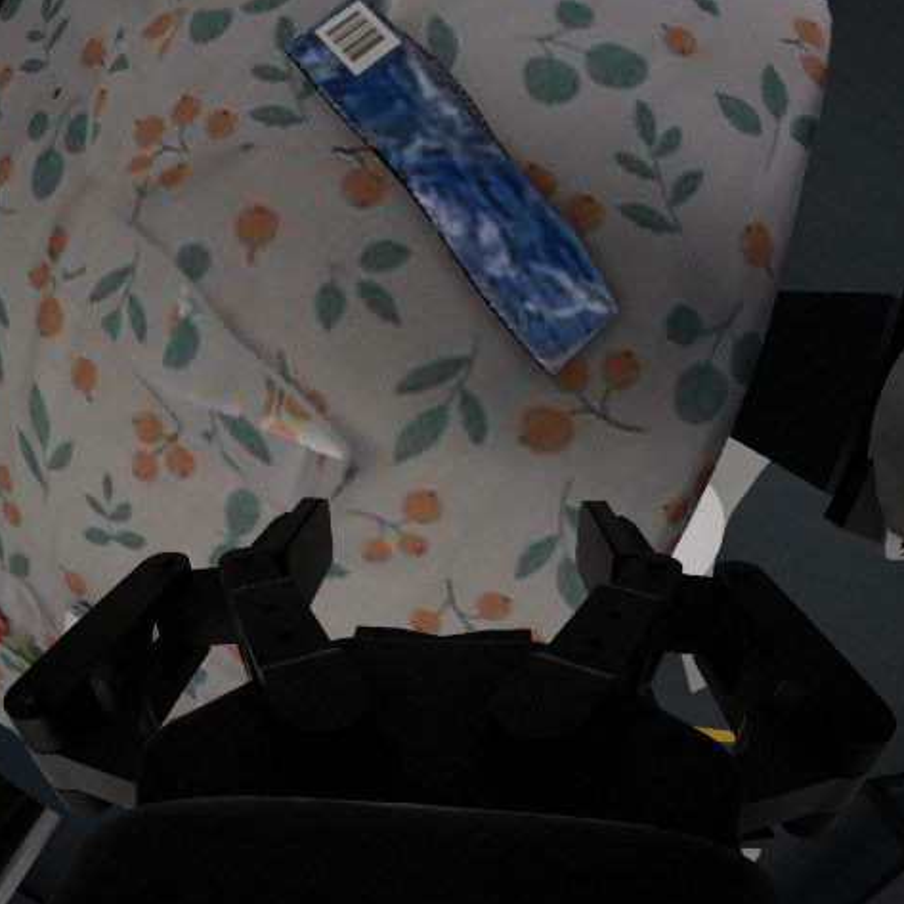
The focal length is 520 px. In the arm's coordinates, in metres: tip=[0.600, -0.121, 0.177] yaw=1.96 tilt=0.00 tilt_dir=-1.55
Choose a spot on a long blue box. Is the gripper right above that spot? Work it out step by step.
Long blue box: at (442, 153)
Where the gripper would land: (461, 430)
Error right in the image ≈ -0.009 m
Error up in the image ≈ 0.137 m
Image right, in the arm's axes = (cos(yaw), sin(yaw)) = (cos(1.96), sin(1.96)) = (-0.379, 0.925)
Image up, in the arm's axes = (-sin(yaw), cos(yaw)) = (-0.925, -0.379)
Move = error right × image right + error up × image up = -0.009 × (-0.379, 0.925) + 0.137 × (-0.925, -0.379) = (-0.123, -0.060) m
New position = tip + move = (0.600, -0.121) + (-0.123, -0.060) = (0.477, -0.181) m
Distance to move = √((-0.123)² + (-0.060)²) = 0.137 m
Lined up (within 0.02 m)? 0.137 ≥ 0.02, so no
